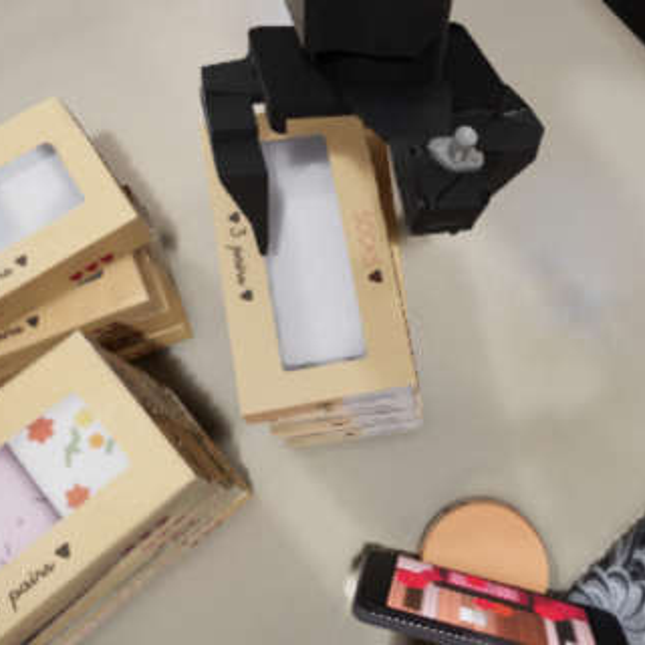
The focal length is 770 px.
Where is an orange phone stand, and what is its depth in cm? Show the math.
Location: (523, 553)
Edge pixels: (433, 525), (547, 555)
Span in pixels = sqrt((547 - 433)^2 + (555 - 525)^2) = 118 px
Real span: about 8.1 cm
Distance from the camera = focal length * real span / span in pixels = 770 * 8.1 / 118 = 52.9 cm
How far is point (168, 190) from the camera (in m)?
0.592
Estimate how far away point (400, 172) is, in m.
0.279
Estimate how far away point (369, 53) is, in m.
0.292
